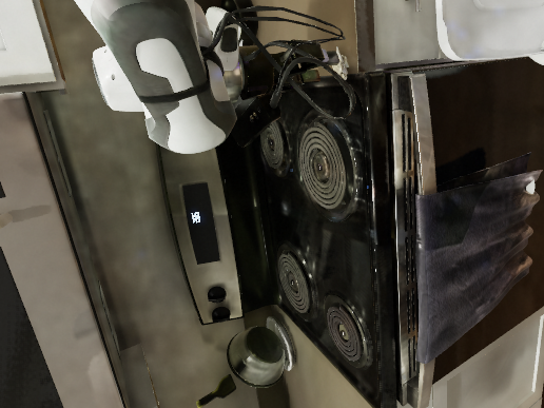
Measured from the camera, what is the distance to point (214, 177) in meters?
1.100

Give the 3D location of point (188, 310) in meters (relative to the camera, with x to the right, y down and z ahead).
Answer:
(-0.275, 0.358, 1.318)

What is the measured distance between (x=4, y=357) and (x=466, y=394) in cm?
116.2

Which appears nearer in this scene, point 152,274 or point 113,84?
point 113,84

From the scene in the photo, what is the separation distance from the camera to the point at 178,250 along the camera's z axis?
3.855ft

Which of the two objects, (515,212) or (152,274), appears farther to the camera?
(152,274)

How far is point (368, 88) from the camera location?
61.4cm

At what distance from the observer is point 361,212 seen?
73.2 centimetres

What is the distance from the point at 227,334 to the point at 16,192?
910 mm

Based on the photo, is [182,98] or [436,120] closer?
[182,98]

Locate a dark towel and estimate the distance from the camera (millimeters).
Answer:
(472,256), 739 millimeters

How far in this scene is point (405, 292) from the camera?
30.42 inches

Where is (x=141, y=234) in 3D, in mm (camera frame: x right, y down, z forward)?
(-385, 91, 1190)

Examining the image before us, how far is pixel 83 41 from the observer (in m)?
1.007

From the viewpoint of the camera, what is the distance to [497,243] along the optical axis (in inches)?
30.38

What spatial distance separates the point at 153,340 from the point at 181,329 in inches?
3.57

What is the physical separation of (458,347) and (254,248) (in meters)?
0.672

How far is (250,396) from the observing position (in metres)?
1.527
